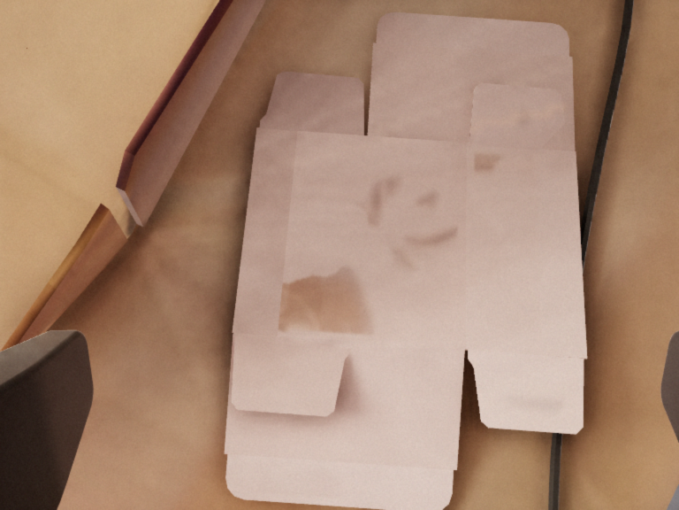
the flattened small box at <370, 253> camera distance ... 10.3 inches.
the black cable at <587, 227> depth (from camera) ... 10.6 inches.
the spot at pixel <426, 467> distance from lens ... 9.8 inches.
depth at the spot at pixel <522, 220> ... 10.6 inches.
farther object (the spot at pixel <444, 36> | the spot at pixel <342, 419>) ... The spot at pixel <444, 36>.
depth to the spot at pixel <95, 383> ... 10.2 inches.
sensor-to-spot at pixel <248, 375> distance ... 9.6 inches.
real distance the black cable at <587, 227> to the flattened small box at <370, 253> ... 3.3 inches.
